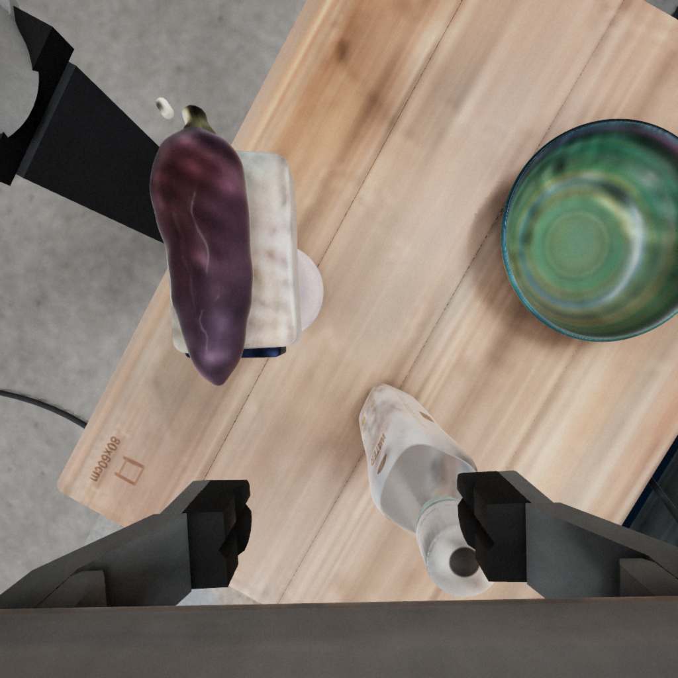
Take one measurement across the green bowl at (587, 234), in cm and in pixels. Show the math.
Actual span ≈ 20.6 cm
Edge pixels: (589, 122), (589, 341)
Span in pixels = 341 − 122 = 219 px
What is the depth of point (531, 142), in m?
0.323
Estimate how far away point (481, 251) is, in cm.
32.9
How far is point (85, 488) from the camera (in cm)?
34.8
